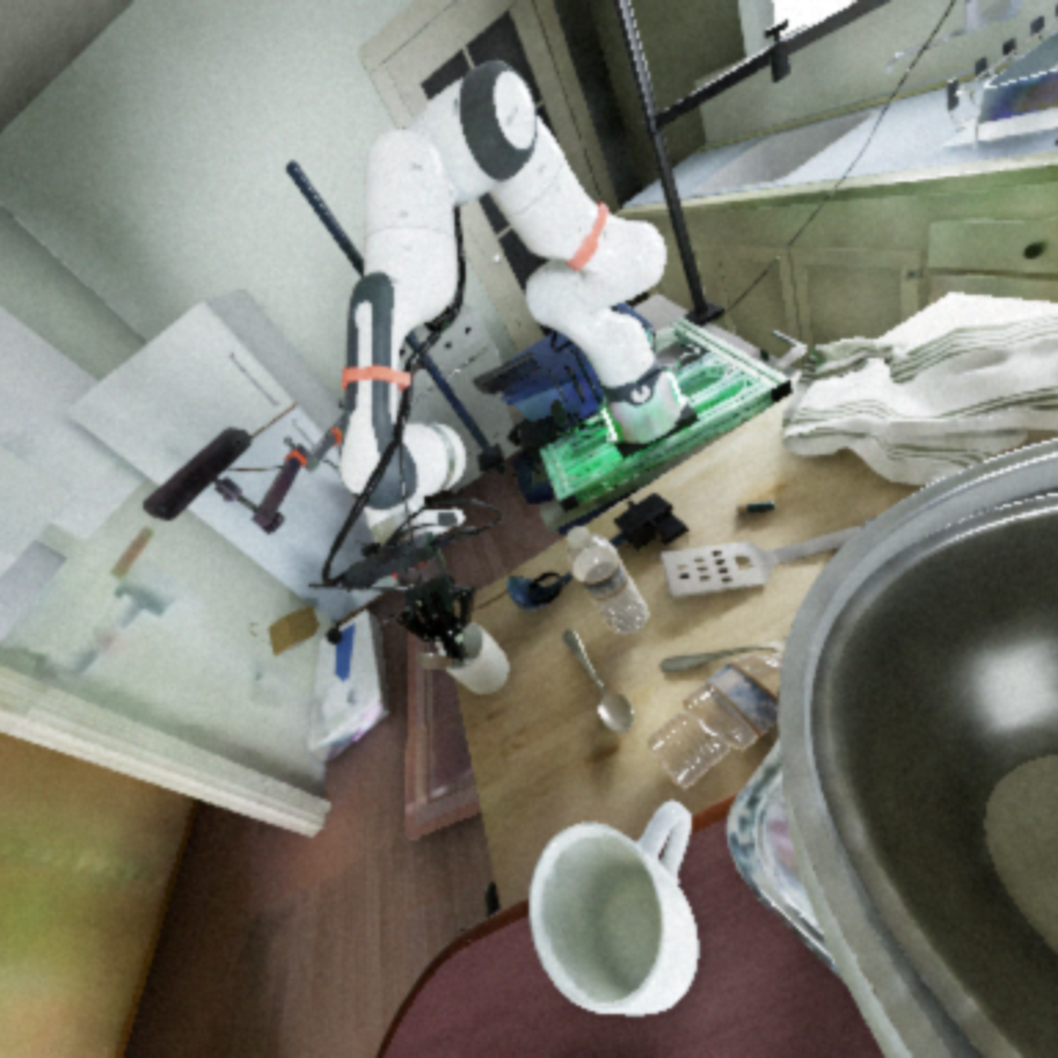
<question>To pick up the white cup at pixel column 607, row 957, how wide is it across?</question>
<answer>My estimate is 0.095 m.</answer>
